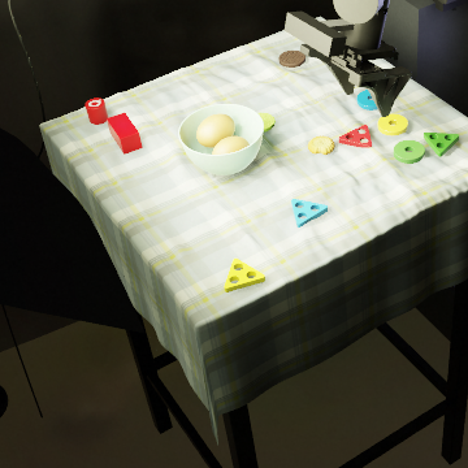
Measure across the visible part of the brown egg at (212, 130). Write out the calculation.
Actual span ≈ 5.8 cm
Edges: (197, 140), (232, 118)
Span in pixels = √((232 − 197)² + (140 − 118)²) = 41 px
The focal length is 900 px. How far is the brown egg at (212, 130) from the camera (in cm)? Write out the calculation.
Distance = focal length × actual span ÷ span in pixels = 900 × 5.8 ÷ 41 = 127.3 cm
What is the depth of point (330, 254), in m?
1.15
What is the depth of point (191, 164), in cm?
128.5
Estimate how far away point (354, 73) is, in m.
1.18
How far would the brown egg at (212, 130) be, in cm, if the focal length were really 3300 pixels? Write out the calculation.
Distance = focal length × actual span ÷ span in pixels = 3300 × 5.8 ÷ 41 = 466.8 cm
